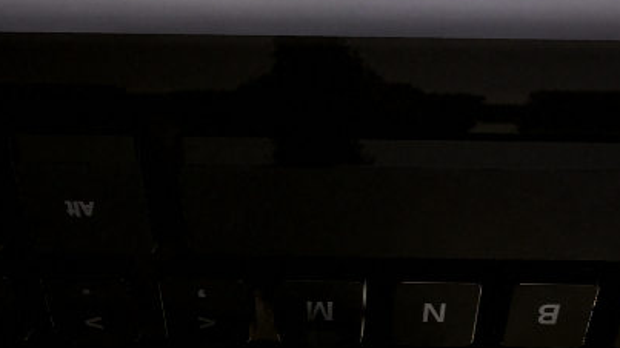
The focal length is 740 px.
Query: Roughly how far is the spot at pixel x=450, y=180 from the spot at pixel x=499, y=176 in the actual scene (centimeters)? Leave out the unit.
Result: 0.7
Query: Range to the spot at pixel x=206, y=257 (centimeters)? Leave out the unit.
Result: 12.0
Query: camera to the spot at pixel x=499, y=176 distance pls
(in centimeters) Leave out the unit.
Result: 10.6
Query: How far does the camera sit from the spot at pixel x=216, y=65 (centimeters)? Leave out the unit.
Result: 10.4
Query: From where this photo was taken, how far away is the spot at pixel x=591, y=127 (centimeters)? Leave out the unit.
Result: 10.5
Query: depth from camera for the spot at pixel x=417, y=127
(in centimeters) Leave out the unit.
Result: 10.6
